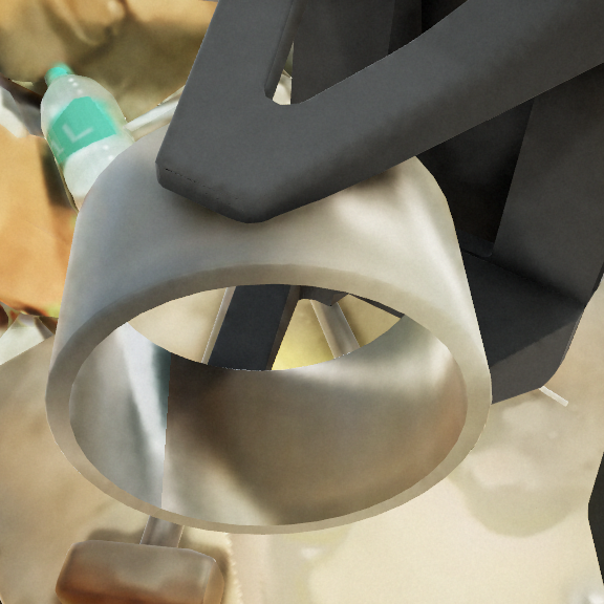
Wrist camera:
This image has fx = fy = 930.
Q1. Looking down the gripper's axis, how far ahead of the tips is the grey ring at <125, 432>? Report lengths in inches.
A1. Approximately 0.7 in

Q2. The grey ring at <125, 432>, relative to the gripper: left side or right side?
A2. Left

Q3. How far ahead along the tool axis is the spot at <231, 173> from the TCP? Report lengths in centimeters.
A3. Approximately 1.0 cm

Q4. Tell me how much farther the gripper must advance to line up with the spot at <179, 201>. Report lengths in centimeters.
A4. Approximately 1.3 cm

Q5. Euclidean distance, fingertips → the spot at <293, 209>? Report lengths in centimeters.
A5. Approximately 3.3 cm

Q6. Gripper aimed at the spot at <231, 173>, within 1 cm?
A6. No

